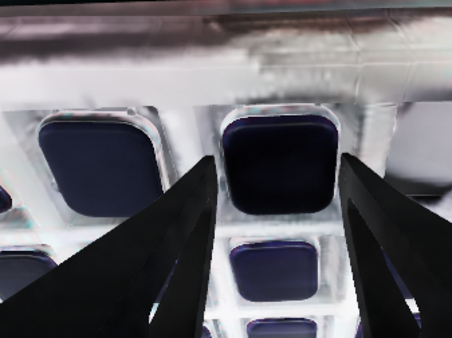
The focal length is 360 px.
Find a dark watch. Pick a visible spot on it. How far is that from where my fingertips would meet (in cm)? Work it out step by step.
Where the fingertips would meet: pixel (277, 168), depth ≈ 11.9 cm
Dark watch: pixel (286, 156), depth ≈ 11.0 cm
Forward = object depth - fingertip depth = 11.0 - 11.9 = -0.9 cm
Right of the fingertips ≈ 0.2 cm
Down from the fingertips ≈ -0.5 cm
Straight-line distance = √(forward² + right² + down²) = √((-0.9)² + 0.2² + (-0.5)²) = 1.0 cm
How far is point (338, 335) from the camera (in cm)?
18.1
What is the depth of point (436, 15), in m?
0.10
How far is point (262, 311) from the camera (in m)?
0.17
